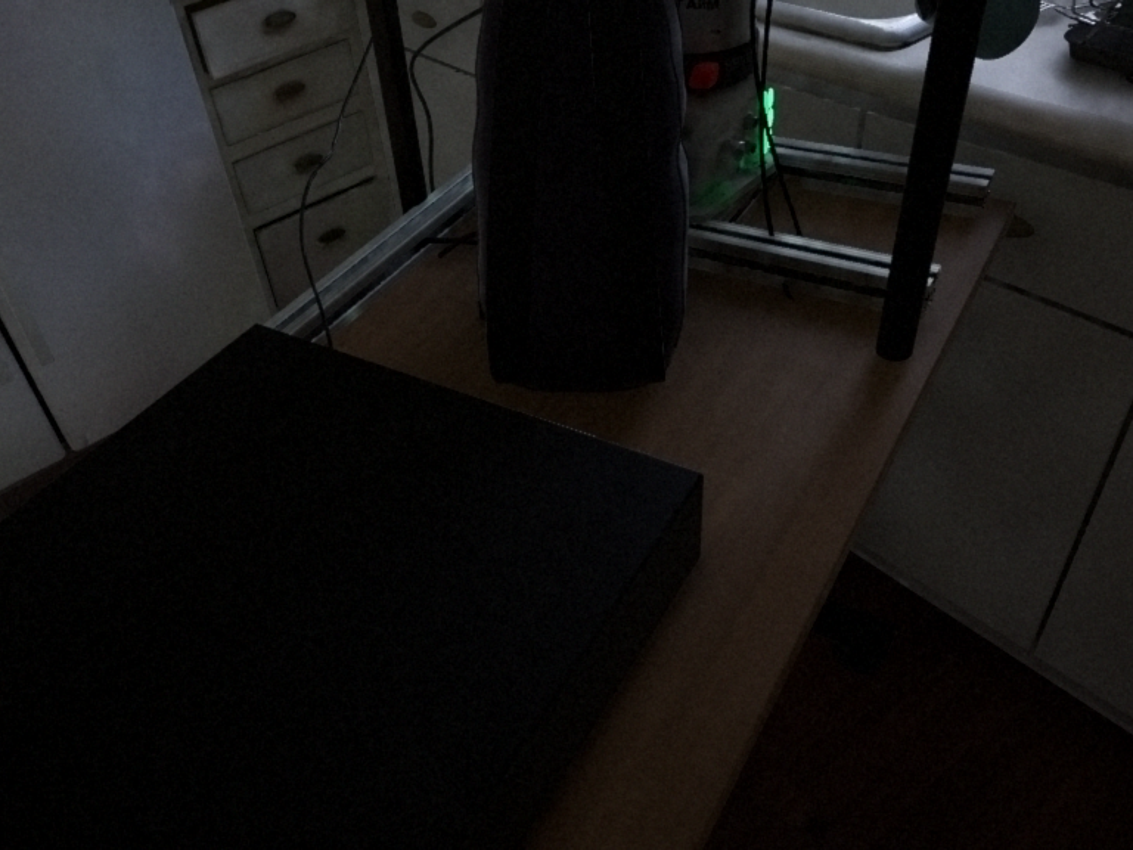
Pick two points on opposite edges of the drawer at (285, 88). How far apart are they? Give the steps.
Actual size ≈ 12.5 cm
Opposite edges: (276, 63), (296, 117)
Size in pixels = √((296 - 276)² + (117 - 63)²) = 58 px
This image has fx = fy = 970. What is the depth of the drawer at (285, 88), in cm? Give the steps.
Depth = focal length × actual size / size in pixels = 970 × 12.5 / 58 = 209.1 cm
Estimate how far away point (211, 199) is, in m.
1.976
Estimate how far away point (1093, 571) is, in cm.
126.6
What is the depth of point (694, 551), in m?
0.709
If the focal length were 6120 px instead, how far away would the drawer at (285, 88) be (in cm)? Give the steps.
Depth = focal length × actual size / size in pixels = 6120 × 12.5 / 58 = 1319.0 cm
